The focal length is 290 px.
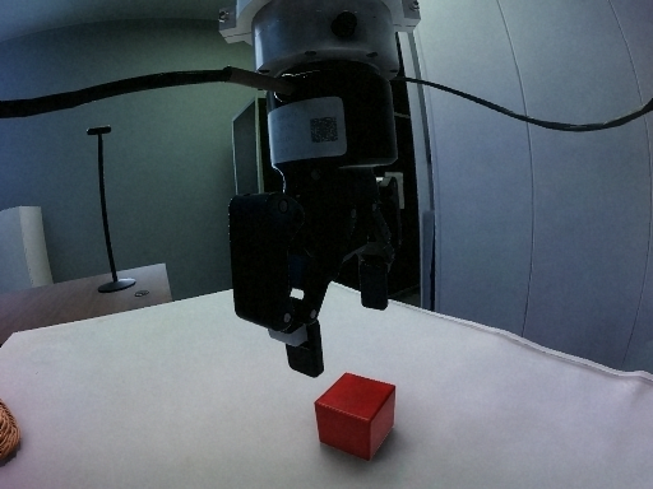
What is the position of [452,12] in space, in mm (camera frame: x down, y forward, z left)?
(-884, 777, -477)

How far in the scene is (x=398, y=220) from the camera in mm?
225

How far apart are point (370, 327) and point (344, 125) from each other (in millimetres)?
359

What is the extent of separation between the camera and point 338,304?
53.5 cm

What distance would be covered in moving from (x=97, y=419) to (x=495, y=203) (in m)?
1.100

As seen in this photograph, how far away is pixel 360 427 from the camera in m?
0.181

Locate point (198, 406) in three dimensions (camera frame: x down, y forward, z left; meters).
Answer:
(0.175, 0.258, 0.138)

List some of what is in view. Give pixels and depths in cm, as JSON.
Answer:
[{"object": "red cube", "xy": [366, 417], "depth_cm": 18.1}]

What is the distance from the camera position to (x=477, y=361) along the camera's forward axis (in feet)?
0.976

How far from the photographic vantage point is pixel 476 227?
3.071 ft

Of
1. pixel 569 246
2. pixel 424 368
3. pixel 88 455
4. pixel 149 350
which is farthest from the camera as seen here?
pixel 569 246

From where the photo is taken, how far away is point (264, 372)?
1.077 feet

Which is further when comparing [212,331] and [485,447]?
[212,331]

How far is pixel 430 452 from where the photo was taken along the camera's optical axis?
18.4 centimetres

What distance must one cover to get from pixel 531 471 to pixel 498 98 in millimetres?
996

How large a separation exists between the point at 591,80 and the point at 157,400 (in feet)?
3.830

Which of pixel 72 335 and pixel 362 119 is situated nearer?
pixel 362 119

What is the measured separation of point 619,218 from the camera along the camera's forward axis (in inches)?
20.02
